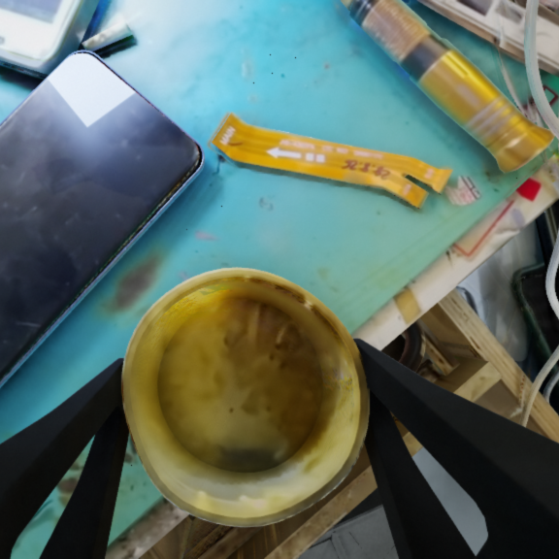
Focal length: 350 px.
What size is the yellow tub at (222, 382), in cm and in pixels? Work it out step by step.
Physical size ≈ 7.0 cm
Opposite edges: (187, 280), (302, 511)
Apparent size = √((302 − 187)² + (511 − 280)²) = 258 px
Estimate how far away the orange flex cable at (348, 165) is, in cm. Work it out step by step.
Physical size ≈ 10.3 cm
Opposite edges: (218, 132), (443, 190)
Apparent size = √((443 − 218)² + (190 − 132)²) = 232 px
Distance from the camera = focal length × physical size ÷ apparent size = 350 × 10.3 ÷ 232 = 15.5 cm
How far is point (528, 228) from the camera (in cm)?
26.6
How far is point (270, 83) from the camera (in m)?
0.16
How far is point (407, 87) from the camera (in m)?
0.16
